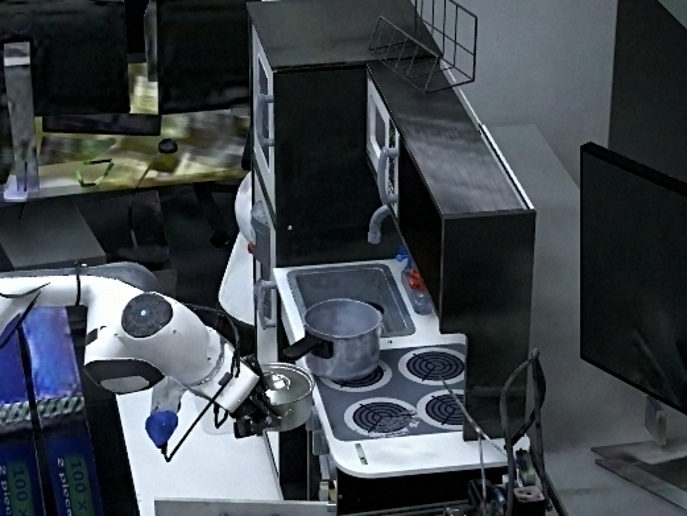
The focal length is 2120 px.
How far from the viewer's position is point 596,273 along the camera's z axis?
3203 millimetres

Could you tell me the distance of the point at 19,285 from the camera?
2.895m

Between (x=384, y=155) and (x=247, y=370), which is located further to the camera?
(x=384, y=155)

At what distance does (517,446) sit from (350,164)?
667mm

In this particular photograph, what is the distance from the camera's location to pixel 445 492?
10.453 ft

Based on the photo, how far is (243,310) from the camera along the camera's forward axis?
4.102m

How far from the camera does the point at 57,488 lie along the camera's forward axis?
4.017 metres

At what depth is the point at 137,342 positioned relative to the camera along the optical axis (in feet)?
9.208

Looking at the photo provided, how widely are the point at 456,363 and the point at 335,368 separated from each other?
8.06 inches

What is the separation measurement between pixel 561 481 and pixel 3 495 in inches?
50.66

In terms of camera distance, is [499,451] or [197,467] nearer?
[499,451]

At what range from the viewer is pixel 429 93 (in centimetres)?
337.6

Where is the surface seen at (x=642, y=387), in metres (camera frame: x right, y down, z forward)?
(0.452, 0.195, 3.217)

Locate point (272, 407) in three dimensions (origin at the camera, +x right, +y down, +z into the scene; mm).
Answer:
(-103, 215, 3064)

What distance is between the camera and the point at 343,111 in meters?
3.534

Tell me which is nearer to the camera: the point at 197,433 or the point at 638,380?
the point at 638,380

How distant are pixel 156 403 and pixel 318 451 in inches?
14.81
